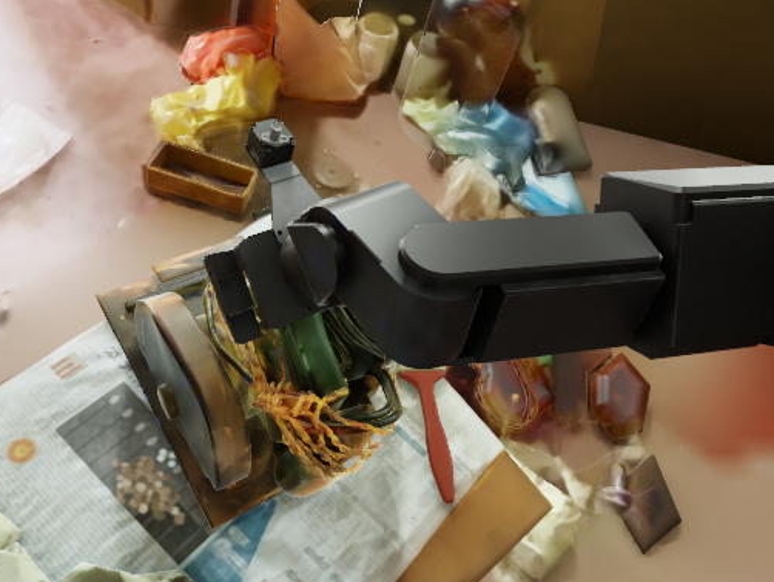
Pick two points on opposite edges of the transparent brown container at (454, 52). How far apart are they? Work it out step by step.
Real span ≈ 26.4 cm
Opposite edges: (419, 41), (507, 70)
Span in the image = √((507 - 419)² + (70 - 41)²) = 93 px
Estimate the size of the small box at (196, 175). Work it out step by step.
Real span ≈ 26.9 cm
Opposite edges: (151, 162), (252, 193)
Span in the image = √((252 - 151)² + (193 - 162)²) = 106 px
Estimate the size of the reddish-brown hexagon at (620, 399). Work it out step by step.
Real span ≈ 15.2 cm
Opposite edges: (598, 418), (645, 380)
Span in the image = √((645 - 598)² + (418 - 380)²) = 60 px
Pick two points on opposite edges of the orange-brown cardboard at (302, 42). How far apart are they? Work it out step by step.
Real span ≈ 24.7 cm
Opposite edges: (274, 42), (355, 42)
Span in the image = 355 - 274 = 81 px
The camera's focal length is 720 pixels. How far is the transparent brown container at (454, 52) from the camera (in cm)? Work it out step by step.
Depth = focal length × real span / span in the image = 720 × 26.4 / 93 = 204.4 cm
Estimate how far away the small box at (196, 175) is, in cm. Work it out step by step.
Depth = focal length × real span / span in the image = 720 × 26.9 / 106 = 182.7 cm
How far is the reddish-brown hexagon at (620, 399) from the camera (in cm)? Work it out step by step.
Depth = focal length × real span / span in the image = 720 × 15.2 / 60 = 182.4 cm
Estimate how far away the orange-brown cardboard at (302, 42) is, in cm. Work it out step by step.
Depth = focal length × real span / span in the image = 720 × 24.7 / 81 = 219.6 cm
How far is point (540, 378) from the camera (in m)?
1.681
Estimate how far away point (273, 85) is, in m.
2.125
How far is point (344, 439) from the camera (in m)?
0.600
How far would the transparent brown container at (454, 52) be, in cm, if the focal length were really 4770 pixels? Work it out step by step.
Depth = focal length × real span / span in the image = 4770 × 26.4 / 93 = 1354.1 cm
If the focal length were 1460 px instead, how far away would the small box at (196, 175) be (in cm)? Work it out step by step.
Depth = focal length × real span / span in the image = 1460 × 26.9 / 106 = 370.5 cm
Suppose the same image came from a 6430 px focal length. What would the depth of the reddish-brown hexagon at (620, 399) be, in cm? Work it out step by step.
Depth = focal length × real span / span in the image = 6430 × 15.2 / 60 = 1628.9 cm
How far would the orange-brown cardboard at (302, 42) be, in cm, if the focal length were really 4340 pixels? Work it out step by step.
Depth = focal length × real span / span in the image = 4340 × 24.7 / 81 = 1323.4 cm
